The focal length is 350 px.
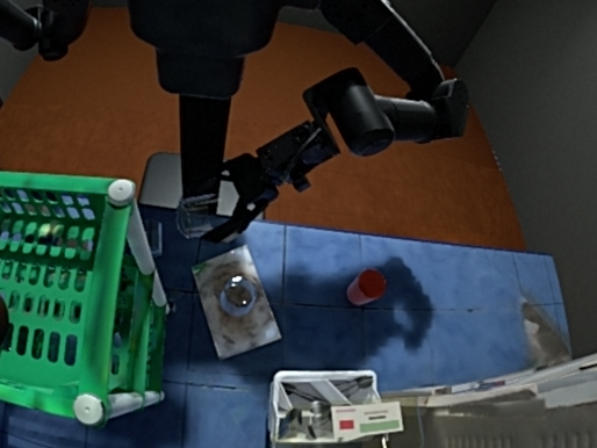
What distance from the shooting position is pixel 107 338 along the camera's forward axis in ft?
0.742

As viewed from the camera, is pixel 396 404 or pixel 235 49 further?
pixel 235 49

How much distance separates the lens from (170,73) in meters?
0.591

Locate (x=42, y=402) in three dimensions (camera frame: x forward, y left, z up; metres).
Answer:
(0.188, 0.190, -0.142)

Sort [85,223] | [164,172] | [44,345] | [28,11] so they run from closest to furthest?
[44,345], [85,223], [28,11], [164,172]

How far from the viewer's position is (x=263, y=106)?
2.262m

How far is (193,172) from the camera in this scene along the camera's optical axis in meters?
1.181

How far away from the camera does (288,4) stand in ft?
1.550

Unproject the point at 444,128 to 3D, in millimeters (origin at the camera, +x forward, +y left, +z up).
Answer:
(594, -277, 174)

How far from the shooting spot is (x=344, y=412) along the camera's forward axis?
44.4cm

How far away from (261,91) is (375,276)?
75.81 inches

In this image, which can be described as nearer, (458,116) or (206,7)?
(206,7)

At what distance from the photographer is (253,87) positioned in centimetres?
233.0

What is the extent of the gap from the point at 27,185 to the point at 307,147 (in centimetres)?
36.8

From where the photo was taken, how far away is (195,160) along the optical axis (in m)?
1.123

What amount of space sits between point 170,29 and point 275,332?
2.074 ft

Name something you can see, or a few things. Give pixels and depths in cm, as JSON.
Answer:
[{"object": "clear glass", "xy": [193, 222], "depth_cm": 55.7}, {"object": "box", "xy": [359, 432], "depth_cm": 42.6}, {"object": "stained chopping board", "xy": [225, 326], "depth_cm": 70.7}]
